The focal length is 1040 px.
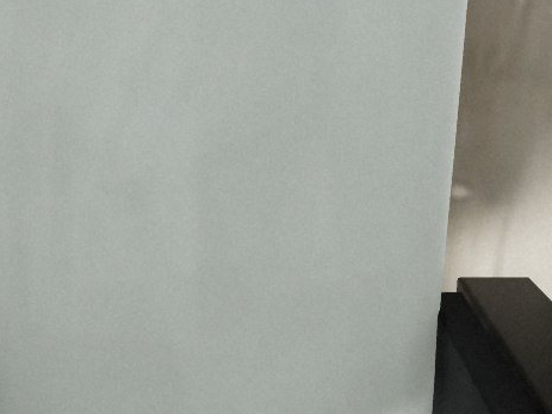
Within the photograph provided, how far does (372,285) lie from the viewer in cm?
8.1

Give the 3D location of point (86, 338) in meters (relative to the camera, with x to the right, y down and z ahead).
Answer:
(-0.015, 0.010, 0.080)

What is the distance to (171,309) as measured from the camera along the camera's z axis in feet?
0.261

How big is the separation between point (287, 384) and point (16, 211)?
0.025 metres

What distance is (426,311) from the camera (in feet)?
0.276

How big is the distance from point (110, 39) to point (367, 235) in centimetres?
2.5

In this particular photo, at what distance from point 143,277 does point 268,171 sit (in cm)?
1.3

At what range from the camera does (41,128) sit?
0.256ft

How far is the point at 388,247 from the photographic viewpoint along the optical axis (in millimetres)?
81

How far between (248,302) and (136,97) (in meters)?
0.018

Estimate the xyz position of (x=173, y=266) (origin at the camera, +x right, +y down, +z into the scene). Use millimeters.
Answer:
(-8, 5, 79)

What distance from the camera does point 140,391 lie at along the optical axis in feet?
0.266

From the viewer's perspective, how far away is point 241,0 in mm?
77

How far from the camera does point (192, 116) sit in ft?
0.254

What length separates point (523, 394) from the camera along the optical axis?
0.071 m

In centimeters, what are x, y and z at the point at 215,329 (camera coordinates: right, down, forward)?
(-0.5, 0.9, 8.0)
